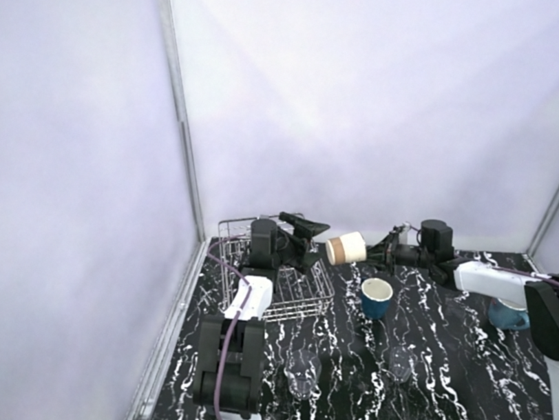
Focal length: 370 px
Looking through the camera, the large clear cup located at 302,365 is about 94cm away.
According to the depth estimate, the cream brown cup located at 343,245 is 93cm from the camera.
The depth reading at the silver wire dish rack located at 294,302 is 101cm.
